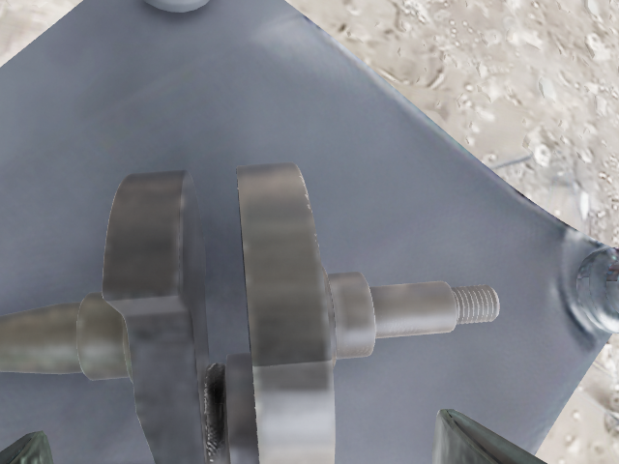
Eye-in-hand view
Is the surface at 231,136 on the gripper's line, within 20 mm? No
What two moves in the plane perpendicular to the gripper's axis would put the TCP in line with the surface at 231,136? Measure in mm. left by 1 / up by 35
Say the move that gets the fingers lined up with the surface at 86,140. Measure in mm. left by 57 / up by 37
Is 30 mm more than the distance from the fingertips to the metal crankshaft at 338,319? No
